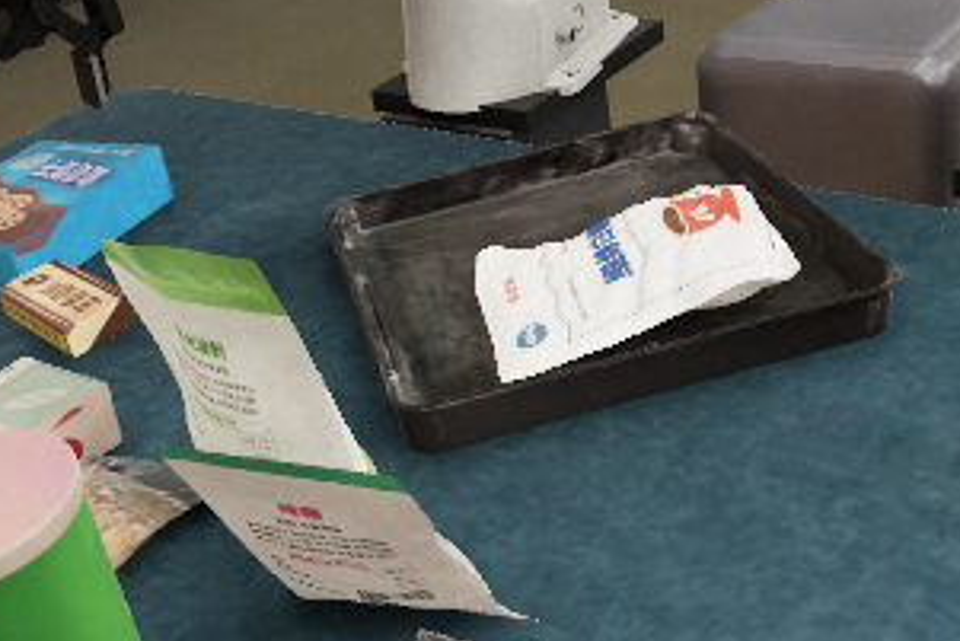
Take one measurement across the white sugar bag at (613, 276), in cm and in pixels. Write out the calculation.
Physical size ≈ 17.4 cm
Endpoints: (485, 319), (771, 224)
Size in the image = sqrt((771 - 485)^2 + (319 - 224)^2) = 301 px
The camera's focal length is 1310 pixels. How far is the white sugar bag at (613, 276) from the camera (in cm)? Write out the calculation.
Depth = focal length * physical size / size in the image = 1310 * 17.4 / 301 = 75.7 cm
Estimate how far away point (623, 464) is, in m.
0.66
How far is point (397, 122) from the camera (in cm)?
114.1
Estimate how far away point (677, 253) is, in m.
0.75
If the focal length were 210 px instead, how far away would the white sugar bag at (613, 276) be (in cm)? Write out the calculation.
Depth = focal length * physical size / size in the image = 210 * 17.4 / 301 = 12.1 cm
